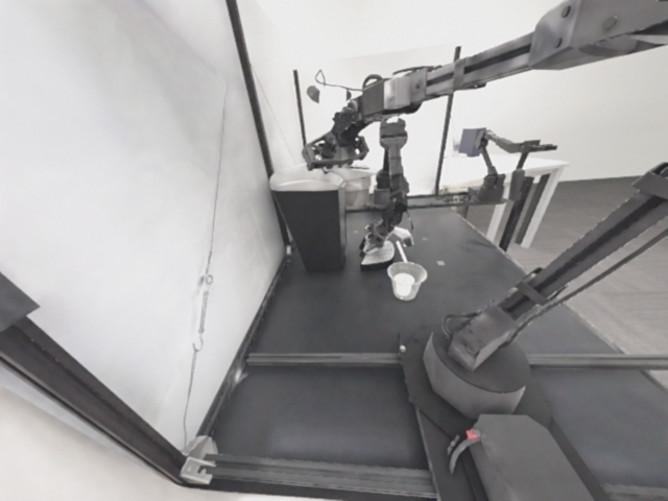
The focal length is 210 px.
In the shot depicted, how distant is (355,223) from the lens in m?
1.015

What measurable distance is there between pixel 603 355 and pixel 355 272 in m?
0.527

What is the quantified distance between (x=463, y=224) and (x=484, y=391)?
789 millimetres

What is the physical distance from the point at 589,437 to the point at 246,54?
3.168 feet

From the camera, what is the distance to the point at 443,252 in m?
0.739

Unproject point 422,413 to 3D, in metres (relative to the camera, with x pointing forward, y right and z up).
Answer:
(0.312, 0.131, -0.243)

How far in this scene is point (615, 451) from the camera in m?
0.286

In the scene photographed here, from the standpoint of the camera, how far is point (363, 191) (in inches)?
24.50

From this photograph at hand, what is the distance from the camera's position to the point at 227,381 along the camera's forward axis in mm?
399

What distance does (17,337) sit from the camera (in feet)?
0.491

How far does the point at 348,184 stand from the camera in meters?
0.600

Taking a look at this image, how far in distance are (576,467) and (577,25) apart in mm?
440

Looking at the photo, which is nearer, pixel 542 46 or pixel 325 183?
pixel 542 46

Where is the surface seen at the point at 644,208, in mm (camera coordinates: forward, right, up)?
(142, 211, 29)

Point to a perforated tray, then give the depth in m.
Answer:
(384, 247), 0.736 m

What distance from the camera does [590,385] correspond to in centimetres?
35.4

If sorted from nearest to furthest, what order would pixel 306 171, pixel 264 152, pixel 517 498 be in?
1. pixel 517 498
2. pixel 306 171
3. pixel 264 152

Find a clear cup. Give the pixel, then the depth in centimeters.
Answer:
(414, 271), 57.2 centimeters

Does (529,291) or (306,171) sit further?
(306,171)
